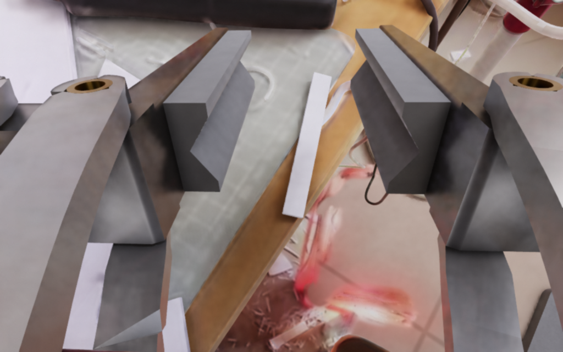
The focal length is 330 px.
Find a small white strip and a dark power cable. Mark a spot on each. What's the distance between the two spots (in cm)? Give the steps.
Small white strip: pixel (314, 110), depth ≈ 14.5 cm
Dark power cable: pixel (433, 38), depth ≈ 17.3 cm
Offset in the image plane ≈ 7.9 cm
Depth offset = 17.3 − 14.5 = 2.8 cm
Total distance = √(offset in the image plane² + depth offset²) = √(7.9² + 2.8²) = 8.4 cm
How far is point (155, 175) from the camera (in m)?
0.054
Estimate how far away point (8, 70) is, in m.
0.163
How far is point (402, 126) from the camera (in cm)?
6.9
